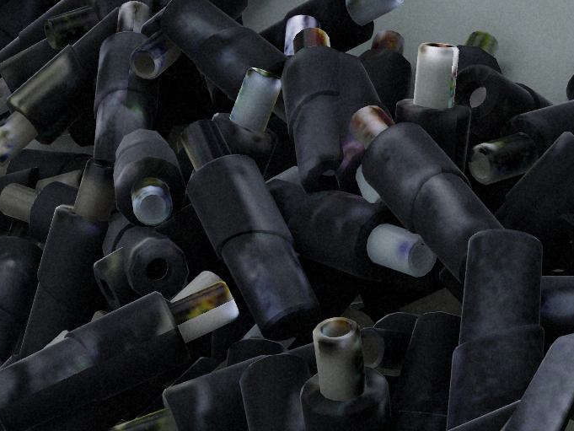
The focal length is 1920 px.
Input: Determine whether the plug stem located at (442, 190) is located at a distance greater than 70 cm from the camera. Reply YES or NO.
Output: NO.
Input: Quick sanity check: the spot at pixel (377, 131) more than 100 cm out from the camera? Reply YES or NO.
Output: NO.
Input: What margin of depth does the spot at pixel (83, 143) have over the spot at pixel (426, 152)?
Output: 14.9 cm more distance.
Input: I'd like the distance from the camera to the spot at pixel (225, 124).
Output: 47.4 cm from the camera.
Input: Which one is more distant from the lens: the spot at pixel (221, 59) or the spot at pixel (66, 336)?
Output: I'd go with the spot at pixel (221, 59).
